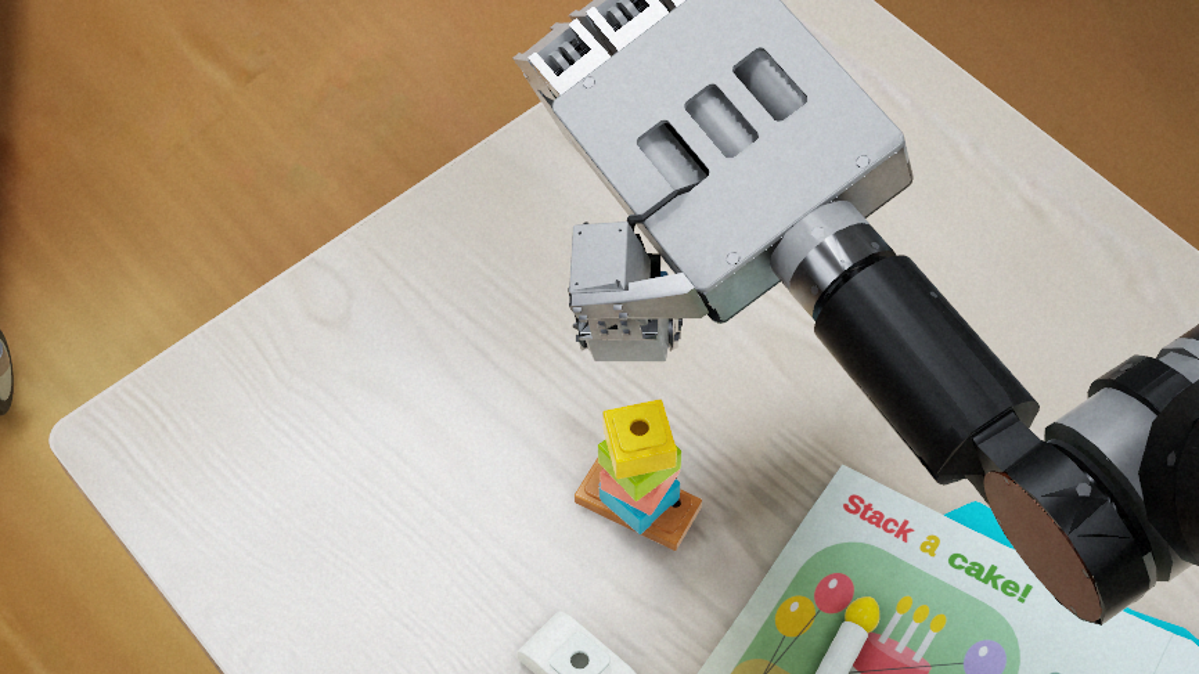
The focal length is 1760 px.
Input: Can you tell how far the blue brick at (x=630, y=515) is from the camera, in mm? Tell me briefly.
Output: Roughly 950 mm.
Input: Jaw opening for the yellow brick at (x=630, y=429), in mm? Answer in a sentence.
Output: My estimate is 33 mm.
